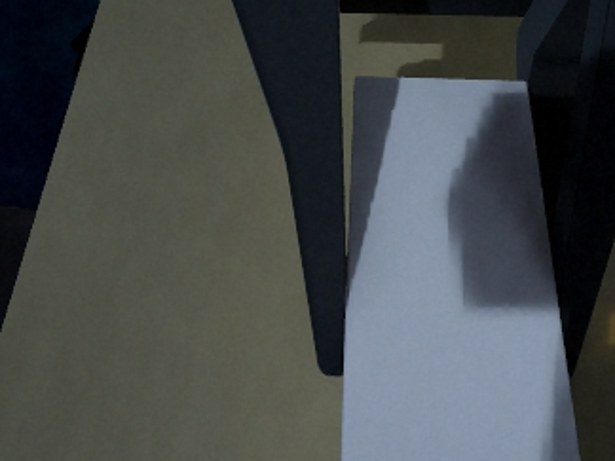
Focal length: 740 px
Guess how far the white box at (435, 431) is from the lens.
Approximately 9 centimeters
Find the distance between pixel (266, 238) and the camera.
Approximately 27 centimeters
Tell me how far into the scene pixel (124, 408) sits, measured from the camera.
Approximately 25 centimeters
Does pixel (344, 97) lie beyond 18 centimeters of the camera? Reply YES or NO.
YES
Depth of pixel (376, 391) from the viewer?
Approximately 10 centimeters
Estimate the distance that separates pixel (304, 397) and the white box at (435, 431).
Approximately 16 centimeters
